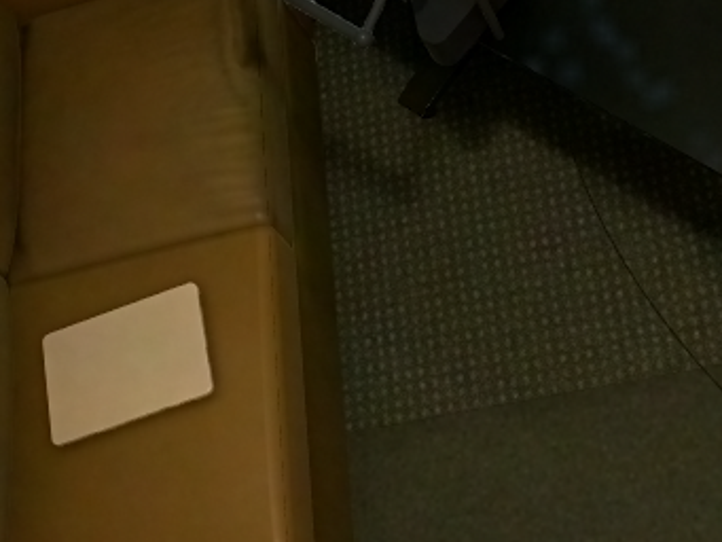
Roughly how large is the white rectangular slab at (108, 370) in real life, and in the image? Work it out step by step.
True size ≈ 30.7 cm
Edges: (46, 392), (206, 336)
Apparent size = sqrt((206 - 46)^2 + (392 - 336)^2) = 170 px
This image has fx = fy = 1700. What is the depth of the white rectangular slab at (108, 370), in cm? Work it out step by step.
Depth = focal length * true size / apparent size = 1700 * 30.7 / 170 = 307.0 cm
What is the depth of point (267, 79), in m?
3.19
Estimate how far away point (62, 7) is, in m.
3.41
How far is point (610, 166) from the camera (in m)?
3.35
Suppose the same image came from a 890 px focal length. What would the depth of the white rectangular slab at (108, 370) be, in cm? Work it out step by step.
Depth = focal length * true size / apparent size = 890 * 30.7 / 170 = 160.7 cm
